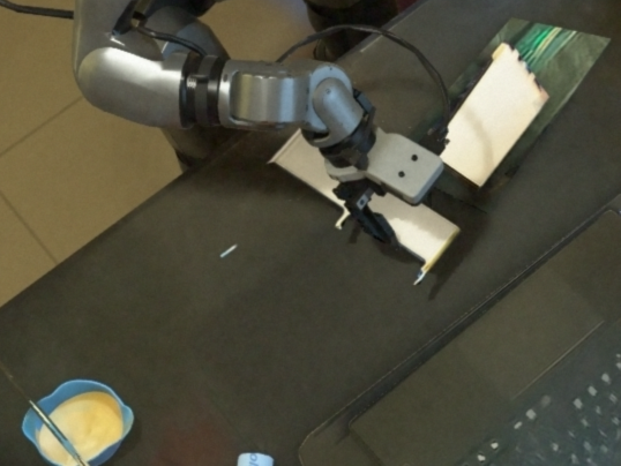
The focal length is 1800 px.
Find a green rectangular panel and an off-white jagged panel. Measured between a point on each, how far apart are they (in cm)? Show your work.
Green rectangular panel: at (560, 55), depth ≈ 181.1 cm
Off-white jagged panel: at (504, 85), depth ≈ 178.9 cm
Offset in the image plane ≈ 6.6 cm
Depth offset = 181.1 − 178.9 = 2.2 cm
Straight-line distance = √(offset in the image plane² + depth offset²) = √(6.6² + 2.2²) = 7.0 cm
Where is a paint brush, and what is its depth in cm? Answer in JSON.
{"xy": [67, 443], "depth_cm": 161.6}
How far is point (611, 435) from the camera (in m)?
1.607
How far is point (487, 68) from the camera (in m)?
1.797
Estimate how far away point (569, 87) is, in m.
1.795
